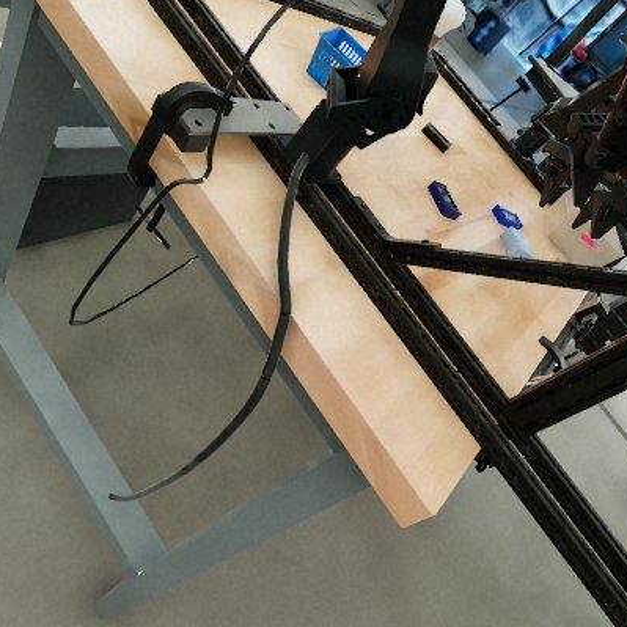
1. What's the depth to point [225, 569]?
1130 millimeters.
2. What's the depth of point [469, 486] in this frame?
1789 millimeters.
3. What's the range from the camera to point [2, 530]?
935 millimeters.
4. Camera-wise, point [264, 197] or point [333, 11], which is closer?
Point [264, 197].
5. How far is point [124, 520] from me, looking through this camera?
839 millimeters.
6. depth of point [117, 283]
1384 millimeters.
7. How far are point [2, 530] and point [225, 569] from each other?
457 millimeters.
